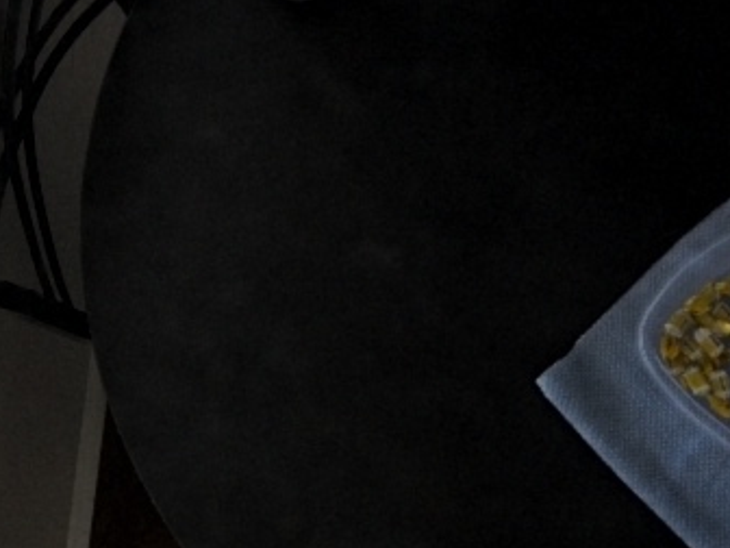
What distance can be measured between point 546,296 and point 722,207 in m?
0.179

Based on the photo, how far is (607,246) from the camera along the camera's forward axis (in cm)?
136.7

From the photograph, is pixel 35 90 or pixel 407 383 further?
pixel 35 90

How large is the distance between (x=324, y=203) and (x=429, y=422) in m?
0.231

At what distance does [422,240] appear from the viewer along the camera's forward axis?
1.381 m

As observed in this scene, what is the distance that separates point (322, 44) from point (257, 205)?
179 millimetres

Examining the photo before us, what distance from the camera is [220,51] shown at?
144.5cm

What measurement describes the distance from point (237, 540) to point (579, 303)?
37.8cm

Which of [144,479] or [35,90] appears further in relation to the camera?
[35,90]

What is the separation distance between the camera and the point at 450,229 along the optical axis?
1382 millimetres

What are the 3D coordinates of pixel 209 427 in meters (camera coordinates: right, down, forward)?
(-0.145, 0.143, 1.353)

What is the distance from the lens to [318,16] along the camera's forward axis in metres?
1.446

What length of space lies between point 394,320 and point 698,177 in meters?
0.311

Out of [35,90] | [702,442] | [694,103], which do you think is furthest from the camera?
[35,90]

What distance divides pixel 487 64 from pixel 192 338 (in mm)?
393

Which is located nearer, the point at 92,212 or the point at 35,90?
the point at 92,212

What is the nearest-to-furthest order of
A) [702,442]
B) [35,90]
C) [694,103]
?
[702,442] < [694,103] < [35,90]

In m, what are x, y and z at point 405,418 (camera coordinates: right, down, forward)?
(0.035, 0.130, 1.342)

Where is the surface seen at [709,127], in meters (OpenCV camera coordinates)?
(0.320, -0.139, 1.387)

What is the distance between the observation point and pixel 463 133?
1.404 meters

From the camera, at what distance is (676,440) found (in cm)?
131.3

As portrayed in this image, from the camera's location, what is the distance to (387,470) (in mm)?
1331

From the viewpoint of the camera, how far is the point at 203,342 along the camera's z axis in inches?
54.05
